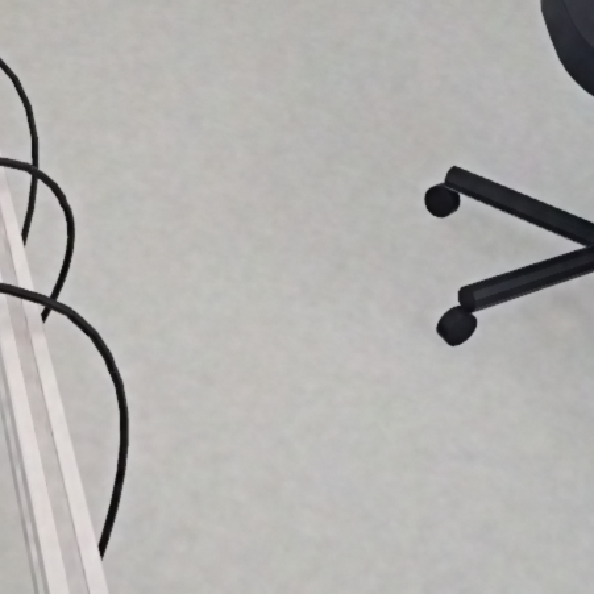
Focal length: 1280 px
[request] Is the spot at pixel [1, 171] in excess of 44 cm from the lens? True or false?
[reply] true
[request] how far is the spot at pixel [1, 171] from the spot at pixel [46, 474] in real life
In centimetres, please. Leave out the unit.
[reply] 20.2
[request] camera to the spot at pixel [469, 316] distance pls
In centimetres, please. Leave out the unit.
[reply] 185.3
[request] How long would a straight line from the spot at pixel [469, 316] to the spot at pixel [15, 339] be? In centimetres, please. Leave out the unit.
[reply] 137.8
